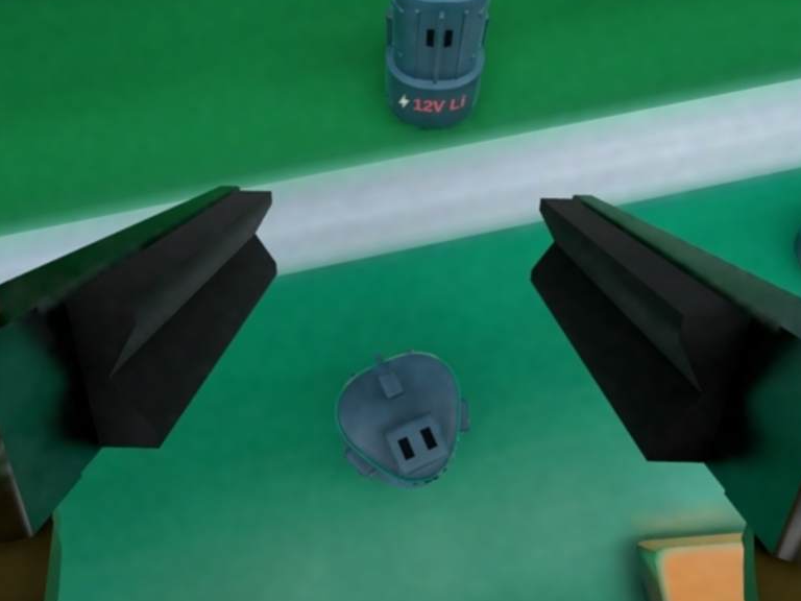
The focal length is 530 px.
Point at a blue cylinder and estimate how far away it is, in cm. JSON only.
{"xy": [413, 401], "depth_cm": 14.9}
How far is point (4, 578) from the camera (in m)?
0.050
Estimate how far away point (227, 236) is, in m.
0.091
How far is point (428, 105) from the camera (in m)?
0.241
